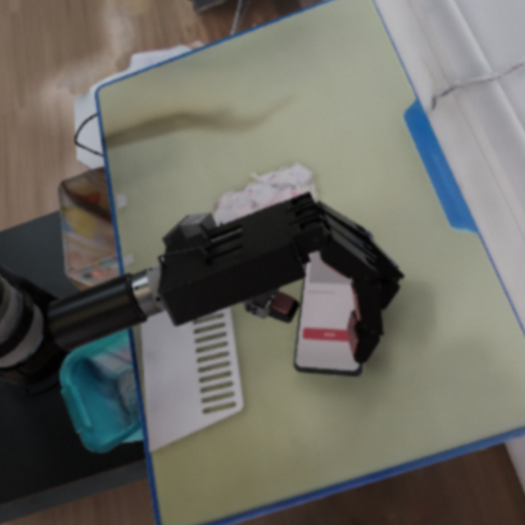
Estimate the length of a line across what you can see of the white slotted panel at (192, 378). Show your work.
Real size ≈ 12.1 cm
Opposite edges: (144, 382), (240, 375)
Apparent size = √((240 − 144)² + (382 − 375)²) = 96 px
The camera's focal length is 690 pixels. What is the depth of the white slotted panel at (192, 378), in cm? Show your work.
Distance from the camera = focal length × real size ÷ apparent size = 690 × 12.1 ÷ 96 = 87.0 cm
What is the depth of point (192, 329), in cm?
85.2
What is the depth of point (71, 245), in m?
1.005
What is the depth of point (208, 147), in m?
0.977
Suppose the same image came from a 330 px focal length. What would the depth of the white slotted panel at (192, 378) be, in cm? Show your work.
Distance from the camera = focal length × real size ÷ apparent size = 330 × 12.1 ÷ 96 = 41.6 cm
